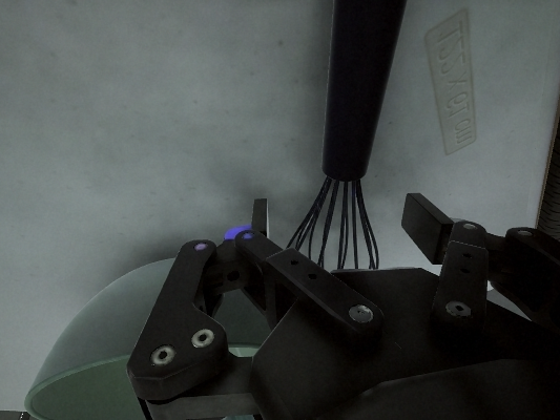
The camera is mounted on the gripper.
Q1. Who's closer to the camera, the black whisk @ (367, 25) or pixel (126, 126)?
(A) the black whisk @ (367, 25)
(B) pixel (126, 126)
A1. A

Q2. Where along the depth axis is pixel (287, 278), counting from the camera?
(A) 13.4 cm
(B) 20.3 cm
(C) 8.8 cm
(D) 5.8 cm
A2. C

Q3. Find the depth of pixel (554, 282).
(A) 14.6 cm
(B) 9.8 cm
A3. B

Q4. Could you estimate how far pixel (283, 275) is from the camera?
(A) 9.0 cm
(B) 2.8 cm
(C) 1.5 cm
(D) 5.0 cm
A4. A

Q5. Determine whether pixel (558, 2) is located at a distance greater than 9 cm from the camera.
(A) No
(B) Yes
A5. B

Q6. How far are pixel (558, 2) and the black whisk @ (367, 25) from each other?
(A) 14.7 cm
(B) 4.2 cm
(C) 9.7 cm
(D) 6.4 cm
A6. C

